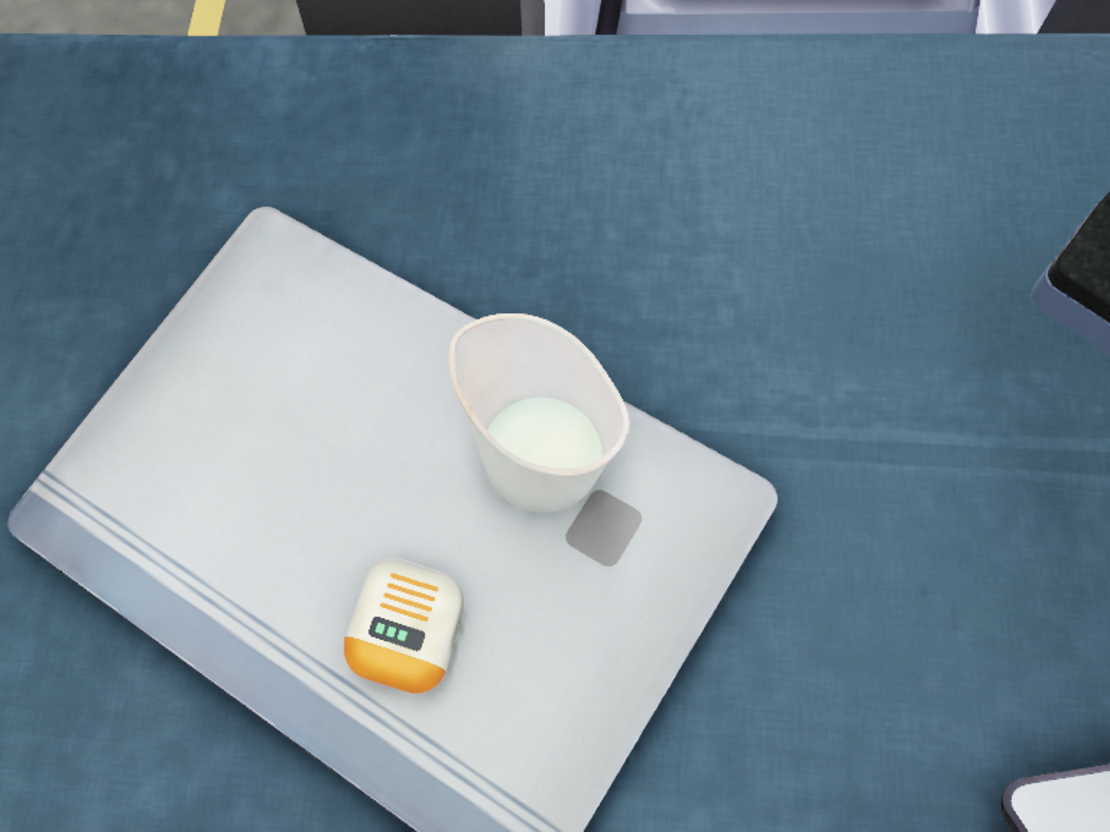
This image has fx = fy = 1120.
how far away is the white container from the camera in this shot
51.8 cm

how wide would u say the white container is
5.9 cm

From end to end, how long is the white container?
8.6 cm

